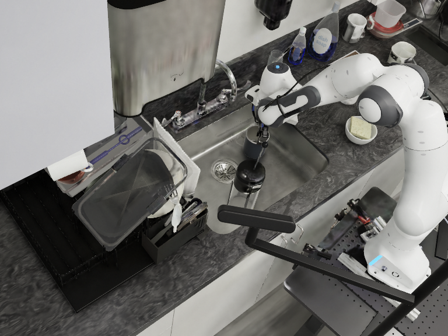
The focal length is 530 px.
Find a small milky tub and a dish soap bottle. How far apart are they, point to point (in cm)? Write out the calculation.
Small milky tub: at (384, 14), depth ~ 224.9 cm
Dish soap bottle: at (322, 45), depth ~ 213.3 cm
Offset in the image plane ~ 32.7 cm
Depth offset = 224.9 - 213.3 = 11.6 cm
Total distance = sqrt(offset in the image plane**2 + depth offset**2) = sqrt(32.7**2 + 11.6**2) = 34.7 cm
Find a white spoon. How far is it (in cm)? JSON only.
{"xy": [176, 212], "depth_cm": 147.4}
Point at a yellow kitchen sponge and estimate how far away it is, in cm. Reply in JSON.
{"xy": [362, 127], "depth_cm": 193.6}
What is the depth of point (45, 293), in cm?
147.5
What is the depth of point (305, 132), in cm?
195.7
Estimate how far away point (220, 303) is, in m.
1.902
